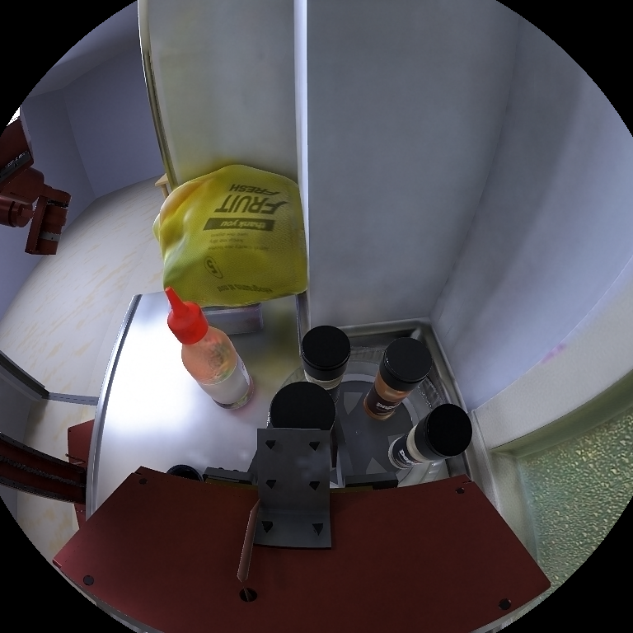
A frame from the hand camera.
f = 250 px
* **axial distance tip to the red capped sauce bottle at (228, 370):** 3.3 centimeters.
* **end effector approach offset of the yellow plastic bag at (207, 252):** 3.8 centimeters.
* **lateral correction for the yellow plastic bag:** Left.
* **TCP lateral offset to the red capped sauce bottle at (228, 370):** Left 7.6 centimeters.
